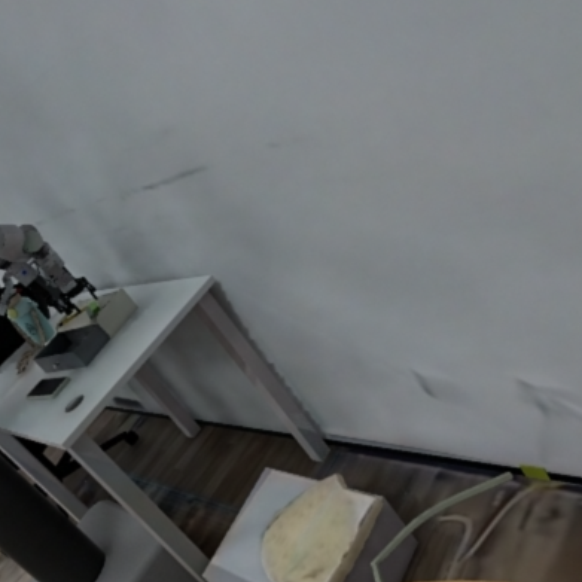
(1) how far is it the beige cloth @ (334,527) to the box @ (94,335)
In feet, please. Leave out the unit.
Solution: 2.7
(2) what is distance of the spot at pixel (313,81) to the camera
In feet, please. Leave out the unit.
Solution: 3.8
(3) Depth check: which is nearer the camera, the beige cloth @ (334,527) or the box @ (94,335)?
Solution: beige cloth
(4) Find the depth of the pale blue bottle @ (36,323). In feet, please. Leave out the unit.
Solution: 7.0
